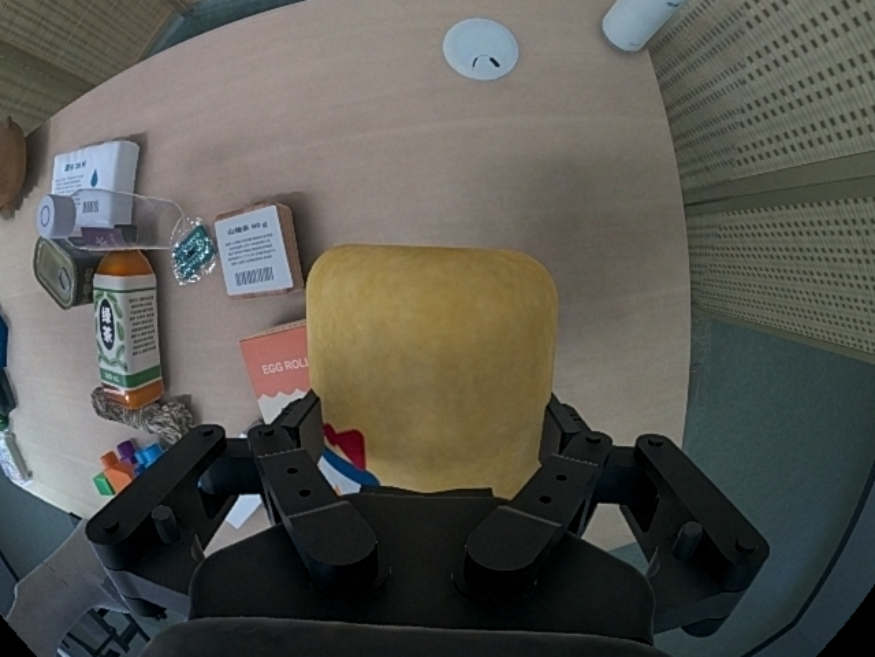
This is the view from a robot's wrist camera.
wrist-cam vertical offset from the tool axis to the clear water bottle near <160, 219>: up: 96 mm
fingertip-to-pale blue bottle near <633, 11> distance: 364 mm
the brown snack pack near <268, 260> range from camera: 292 mm
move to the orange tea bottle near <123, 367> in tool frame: left: 314 mm, then down: 49 mm, then forward: 127 mm
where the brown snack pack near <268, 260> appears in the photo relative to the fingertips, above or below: above
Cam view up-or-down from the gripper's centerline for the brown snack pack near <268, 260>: up
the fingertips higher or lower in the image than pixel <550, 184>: lower
